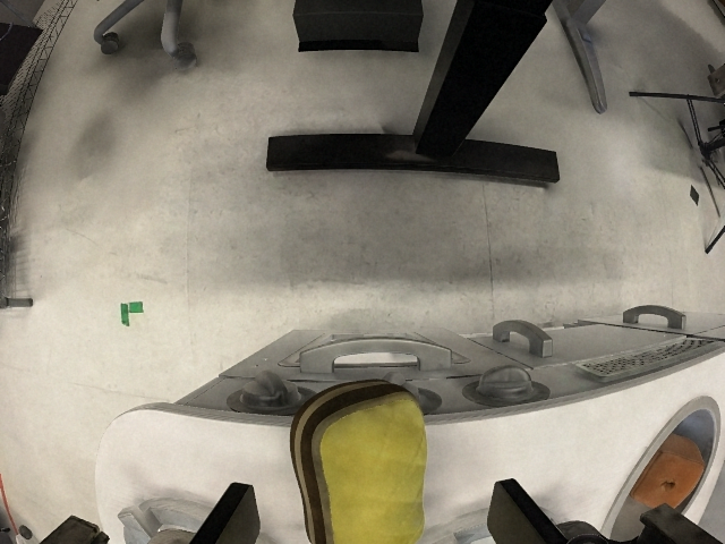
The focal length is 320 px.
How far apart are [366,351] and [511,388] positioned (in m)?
0.118

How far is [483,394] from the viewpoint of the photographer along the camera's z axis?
179 millimetres

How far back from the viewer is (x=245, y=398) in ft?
0.567

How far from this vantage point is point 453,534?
0.396ft

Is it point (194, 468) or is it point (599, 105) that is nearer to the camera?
point (194, 468)

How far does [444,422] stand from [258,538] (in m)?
0.123

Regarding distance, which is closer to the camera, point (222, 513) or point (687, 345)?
point (222, 513)

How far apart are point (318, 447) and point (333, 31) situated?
0.715 metres

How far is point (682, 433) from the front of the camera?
167 millimetres

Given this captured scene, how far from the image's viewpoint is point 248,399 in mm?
170

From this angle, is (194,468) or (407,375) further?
(407,375)

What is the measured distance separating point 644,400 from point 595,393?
0.046 metres

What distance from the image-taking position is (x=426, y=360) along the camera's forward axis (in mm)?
249

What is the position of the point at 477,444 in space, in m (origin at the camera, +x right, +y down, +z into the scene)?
(0.057, 0.086, 0.135)

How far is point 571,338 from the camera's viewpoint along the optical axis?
0.330 m

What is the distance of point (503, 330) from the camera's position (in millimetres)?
348

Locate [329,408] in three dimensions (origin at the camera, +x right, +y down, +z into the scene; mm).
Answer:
(-11, 45, 99)
